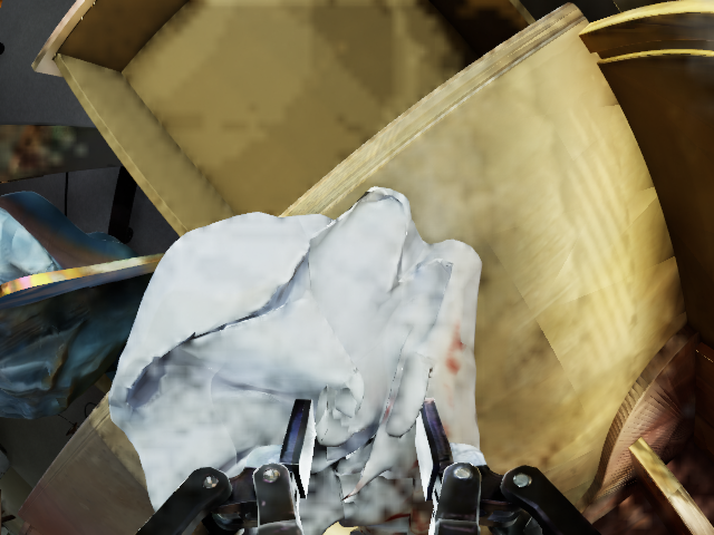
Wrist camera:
Operator: How far off is the point at <605, 368> from whoever took this picture?
1. 53 millimeters 2. 222 millimeters 3. 108 millimeters
Robot: 2
Operator: What's the distance from my viewpoint to the point at <520, 515>?
1. 87 millimeters 2. 146 millimeters
Robot: 1
Operator: Depth-wise, how much farther is the point at <92, 349> than the point at <374, 146>?
1. 76 millimeters 2. 45 millimeters 3. 131 millimeters
Robot: 3
Operator: Need the farther of the point at <157, 181> and the point at <240, 119> from the camera.
1. the point at <157, 181> 2. the point at <240, 119>
Robot: 2
Operator: Please tell me the depth of the point at <501, 56> as seen from the camera.
1. 667 millimeters 2. 257 millimeters 3. 160 millimeters 4. 414 millimeters
Robot: 3
Operator: Estimate the distance that separates the point at <240, 119> and the point at <374, 146>.
1. 610 millimeters 2. 125 millimeters 3. 360 millimeters 4. 212 millimeters
Robot: 4
